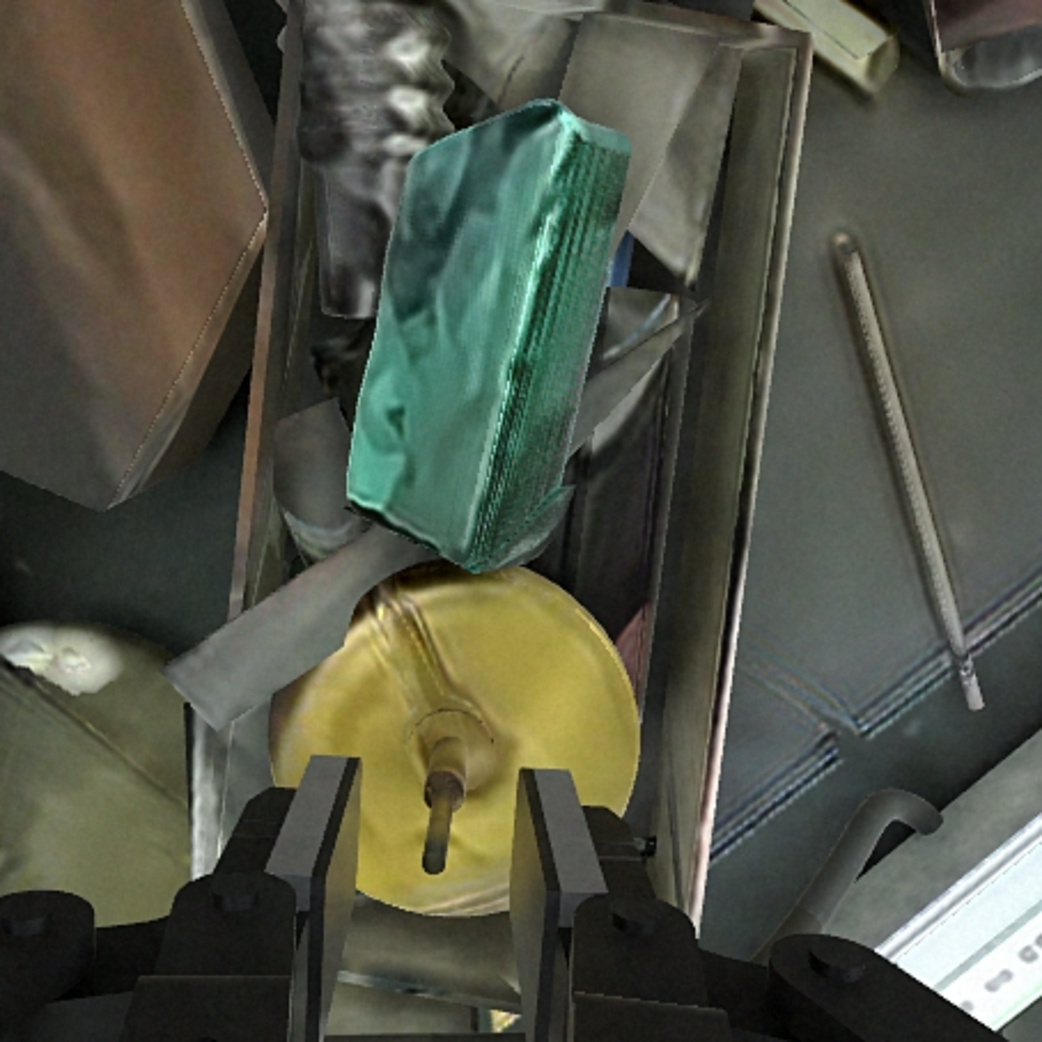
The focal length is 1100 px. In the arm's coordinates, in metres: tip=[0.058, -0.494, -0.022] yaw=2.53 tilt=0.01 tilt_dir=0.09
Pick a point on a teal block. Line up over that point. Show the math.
Teal block: at (469, 200)
Spot straight below the gripper: (438, 798)
Gap right in the picture ≈ -0.001 m
Gap up in the picture ≈ 0.085 m
Picture right, in the arm's axes = (cos(yaw), sin(yaw)) = (cos(2.53), sin(2.53)) = (-0.819, 0.574)
Picture up, in the arm's axes = (-sin(yaw), cos(yaw)) = (-0.574, -0.819)
Move = gap right × picture right + gap up × picture up = -0.001 × (-0.819, 0.574) + 0.085 × (-0.574, -0.819) = (-0.048, -0.070) m
New position = tip + move = (0.058, -0.494) + (-0.048, -0.070) = (0.010, -0.564) m
Distance to move = √((-0.048)² + (-0.070)²) = 0.085 m
Lined up before the move (within 0.02 m)? 0.085 ≥ 0.02, so no
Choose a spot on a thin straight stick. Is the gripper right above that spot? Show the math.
Thin straight stick: at (953, 636)
Spot straight below the gripper: (438, 798)
Gap right in the picture ≈ 0.105 m
Gap up in the picture ≈ 0.011 m
Picture right, in the arm's axes = (cos(yaw), sin(yaw)) = (cos(2.53), sin(2.53)) = (-0.819, 0.574)
Picture up, in the arm's axes = (-sin(yaw), cos(yaw)) = (-0.574, -0.819)
Move = gap right × picture right + gap up × picture up = 0.105 × (-0.819, 0.574) + 0.011 × (-0.574, -0.819) = (-0.092, 0.051) m
New position = tip + move = (0.058, -0.494) + (-0.092, 0.051) = (-0.034, -0.443) m
Distance to move = √((-0.092)² + 0.051²) = 0.105 m
Lined up (within 0.02 m)? 0.105 ≥ 0.02, so no
